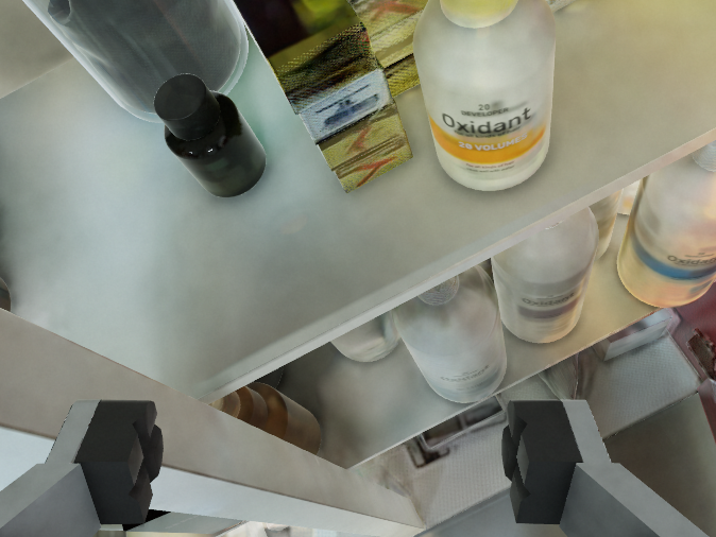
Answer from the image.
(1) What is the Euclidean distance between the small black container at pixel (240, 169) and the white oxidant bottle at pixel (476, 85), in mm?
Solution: Around 163 mm.
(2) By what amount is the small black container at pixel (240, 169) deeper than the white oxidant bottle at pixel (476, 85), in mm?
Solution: Around 105 mm.
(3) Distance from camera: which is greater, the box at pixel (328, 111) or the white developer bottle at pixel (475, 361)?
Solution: The white developer bottle.
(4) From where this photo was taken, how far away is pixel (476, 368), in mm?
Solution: Around 595 mm.
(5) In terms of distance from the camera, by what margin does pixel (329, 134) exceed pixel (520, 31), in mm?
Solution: Around 66 mm.
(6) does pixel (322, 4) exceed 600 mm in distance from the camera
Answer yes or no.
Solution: No.
